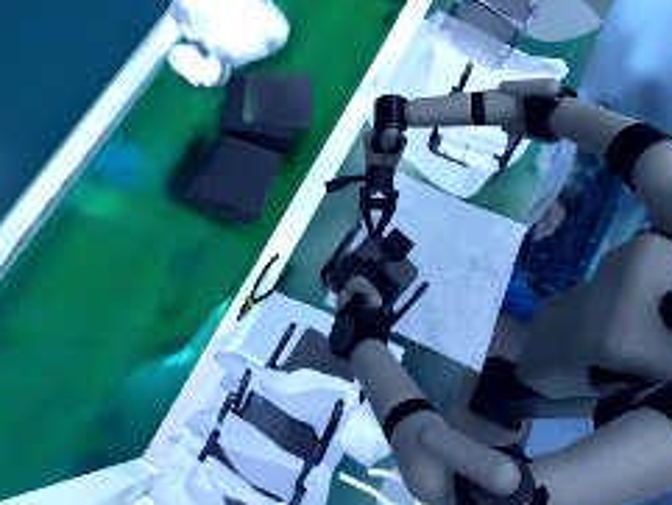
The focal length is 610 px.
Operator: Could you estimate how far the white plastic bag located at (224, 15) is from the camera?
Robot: 1.30 m
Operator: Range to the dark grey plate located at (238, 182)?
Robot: 1.24 m
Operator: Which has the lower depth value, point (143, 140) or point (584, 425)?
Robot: Point (143, 140)
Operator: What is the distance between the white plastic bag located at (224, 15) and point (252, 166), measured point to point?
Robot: 0.35 m
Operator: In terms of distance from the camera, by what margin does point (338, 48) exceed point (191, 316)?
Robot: 0.18 m
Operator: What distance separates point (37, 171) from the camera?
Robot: 1.23 m
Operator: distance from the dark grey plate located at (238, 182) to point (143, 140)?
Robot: 0.23 m
